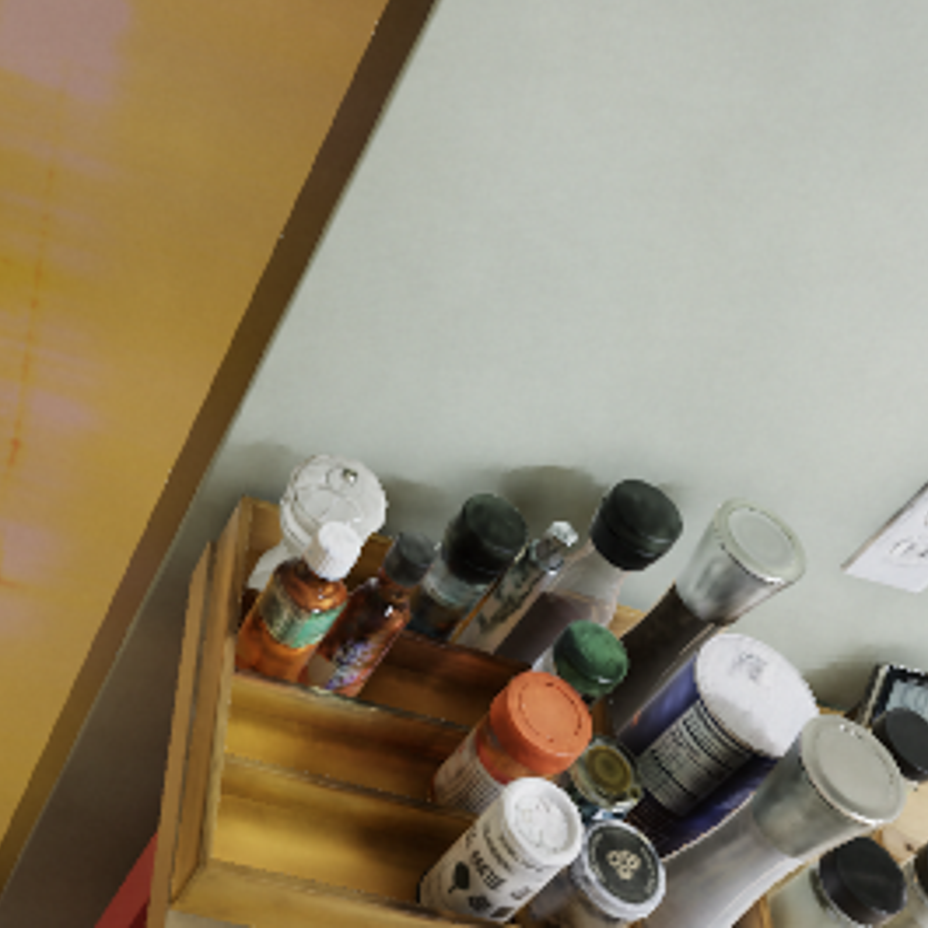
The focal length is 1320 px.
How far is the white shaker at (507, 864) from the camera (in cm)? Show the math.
Physical span ≈ 4.8 cm
Edge pixels: (469, 826), (535, 892)
Span in the image = √((535 − 469)² + (892 − 826)²) = 93 px
Depth = focal length × physical span / span in the image = 1320 × 4.8 / 93 = 68.1 cm
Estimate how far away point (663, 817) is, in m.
0.82
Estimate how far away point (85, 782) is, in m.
1.14
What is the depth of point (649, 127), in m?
0.69
